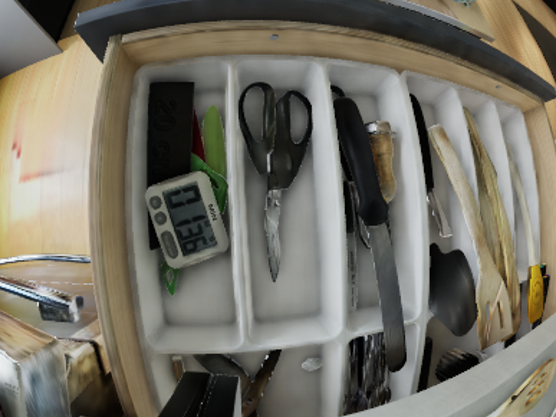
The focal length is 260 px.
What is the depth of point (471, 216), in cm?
24.1
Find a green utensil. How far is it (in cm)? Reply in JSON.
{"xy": [213, 151], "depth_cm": 25.8}
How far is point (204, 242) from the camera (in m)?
0.240
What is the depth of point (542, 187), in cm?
26.6
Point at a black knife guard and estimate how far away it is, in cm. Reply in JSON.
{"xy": [170, 120], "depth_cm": 23.8}
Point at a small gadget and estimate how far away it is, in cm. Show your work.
Position in the image: (196, 233)
Opposite edges: (173, 178), (201, 261)
Apparent span = √((201 - 173)² + (261 - 178)²) = 88 px
Actual span ≈ 8.1 cm
Distance = focal length · actual span / apparent span = 260 · 8.1 / 88 = 23.9 cm
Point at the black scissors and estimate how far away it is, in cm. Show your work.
Position in the image: (266, 157)
Opposite edges: (275, 95), (275, 281)
Apparent span = 281 - 95 = 186 px
Actual span ≈ 18.9 cm
Distance = focal length · actual span / apparent span = 260 · 18.9 / 186 = 26.4 cm
